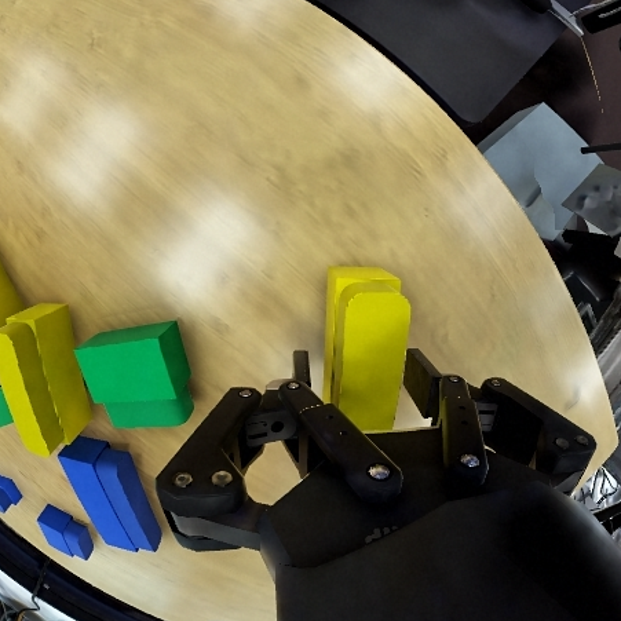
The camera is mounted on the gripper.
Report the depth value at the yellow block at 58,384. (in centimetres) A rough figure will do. 16cm
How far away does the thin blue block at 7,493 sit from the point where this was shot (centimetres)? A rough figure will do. 21cm
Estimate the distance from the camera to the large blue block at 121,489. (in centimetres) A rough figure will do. 19cm
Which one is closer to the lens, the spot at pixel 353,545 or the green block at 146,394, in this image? the spot at pixel 353,545
